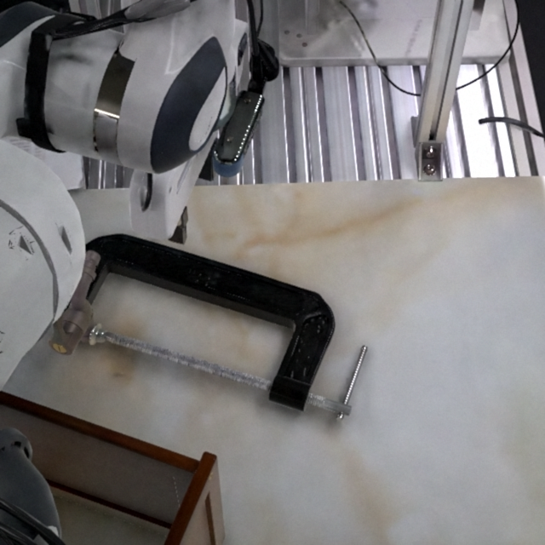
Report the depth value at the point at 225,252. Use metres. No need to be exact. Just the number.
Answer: 1.2
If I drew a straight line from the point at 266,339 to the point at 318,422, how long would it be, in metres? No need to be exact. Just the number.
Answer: 0.1
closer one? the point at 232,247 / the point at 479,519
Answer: point at 479,519
